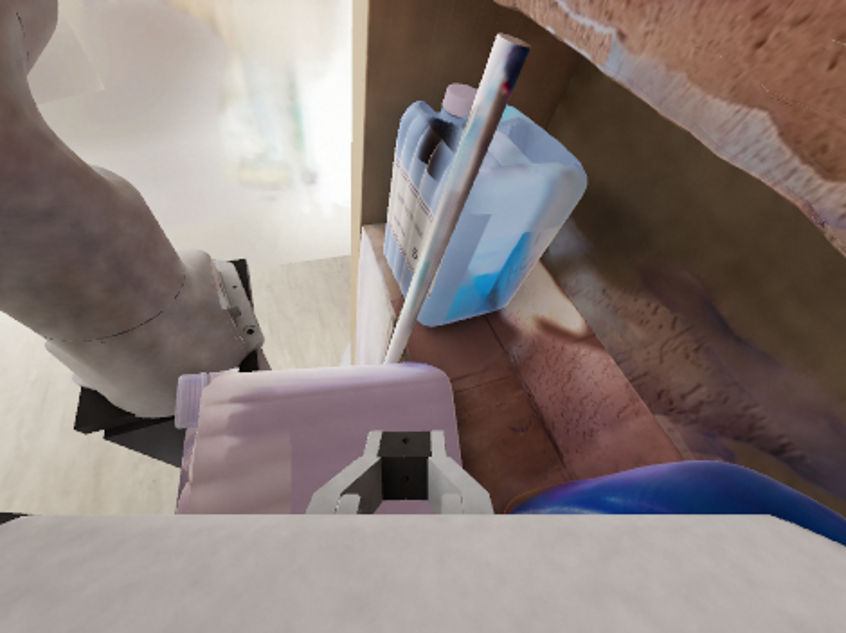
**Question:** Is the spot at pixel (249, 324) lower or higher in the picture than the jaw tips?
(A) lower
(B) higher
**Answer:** (B) higher

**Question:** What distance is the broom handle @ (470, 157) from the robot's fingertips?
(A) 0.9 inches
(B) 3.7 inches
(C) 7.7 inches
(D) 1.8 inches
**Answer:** (C) 7.7 inches

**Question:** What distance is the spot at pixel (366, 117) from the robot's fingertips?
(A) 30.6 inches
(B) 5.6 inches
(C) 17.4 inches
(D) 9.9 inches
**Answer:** (C) 17.4 inches

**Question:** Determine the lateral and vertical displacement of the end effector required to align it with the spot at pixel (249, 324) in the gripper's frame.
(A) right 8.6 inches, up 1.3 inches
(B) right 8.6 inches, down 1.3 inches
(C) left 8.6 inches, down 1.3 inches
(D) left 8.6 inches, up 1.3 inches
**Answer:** (C) left 8.6 inches, down 1.3 inches

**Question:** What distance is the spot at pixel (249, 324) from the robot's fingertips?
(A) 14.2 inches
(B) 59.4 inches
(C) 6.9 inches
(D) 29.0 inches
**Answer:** (A) 14.2 inches

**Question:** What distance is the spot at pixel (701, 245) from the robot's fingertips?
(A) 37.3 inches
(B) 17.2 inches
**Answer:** (B) 17.2 inches

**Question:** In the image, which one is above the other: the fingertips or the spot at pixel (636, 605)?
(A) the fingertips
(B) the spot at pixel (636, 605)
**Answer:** (A) the fingertips

